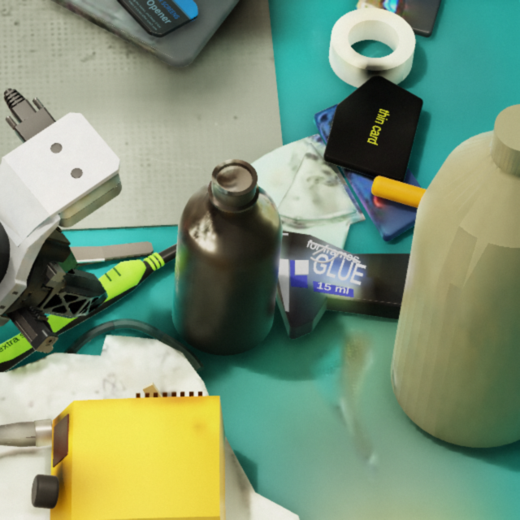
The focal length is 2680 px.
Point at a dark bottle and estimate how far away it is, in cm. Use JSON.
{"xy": [237, 294], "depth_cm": 148.2}
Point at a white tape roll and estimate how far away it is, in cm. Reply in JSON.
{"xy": [343, 40], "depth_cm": 164.8}
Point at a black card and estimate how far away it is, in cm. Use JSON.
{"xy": [390, 113], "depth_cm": 162.1}
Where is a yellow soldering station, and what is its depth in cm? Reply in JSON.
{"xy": [142, 478], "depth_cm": 142.8}
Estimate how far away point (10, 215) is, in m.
1.421
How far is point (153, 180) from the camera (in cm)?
160.6
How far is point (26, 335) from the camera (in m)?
1.448
